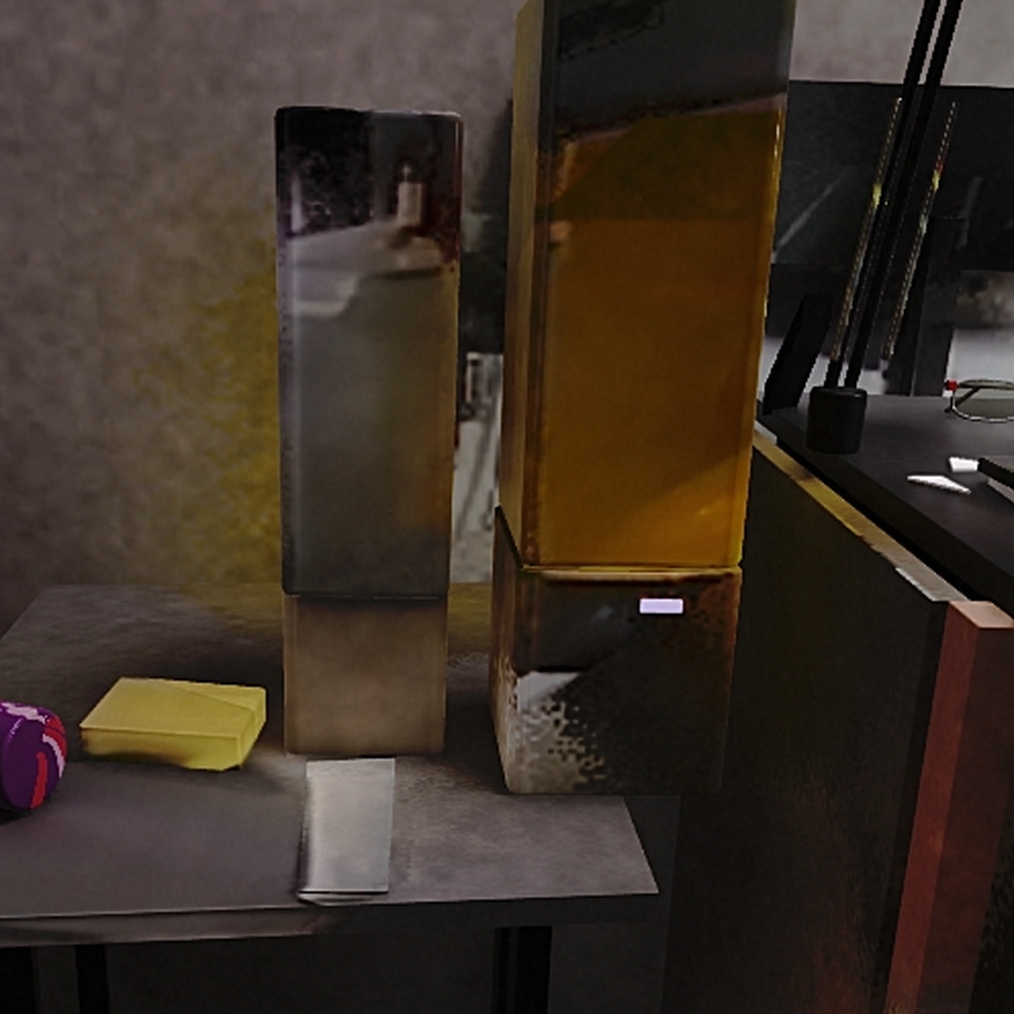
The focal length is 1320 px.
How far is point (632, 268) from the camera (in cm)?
75.2
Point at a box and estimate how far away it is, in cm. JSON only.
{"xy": [569, 638], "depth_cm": 82.1}
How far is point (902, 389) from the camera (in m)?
1.257
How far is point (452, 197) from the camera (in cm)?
77.8
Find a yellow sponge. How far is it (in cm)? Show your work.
Location: (148, 714)
Edges: (86, 717), (261, 729)
Apparent size = sqrt((261 - 86)^2 + (729 - 717)^2) = 175 px
True size ≈ 11.8 cm
Distance from the camera = focal length * true size / apparent size = 1320 * 11.8 / 175 = 89.0 cm
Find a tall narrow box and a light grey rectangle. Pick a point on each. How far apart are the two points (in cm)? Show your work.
Tall narrow box: pixel (356, 182), depth ≈ 77.0 cm
Light grey rectangle: pixel (334, 857), depth ≈ 76.5 cm
Gap in the image plane ≈ 39.2 cm
Depth gap = 77.0 - 76.5 = 0.5 cm
Straight-line distance = sqrt(gap in the image plane^2 + depth gap^2) = sqrt(39.2^2 + 0.5^2) = 39.2 cm
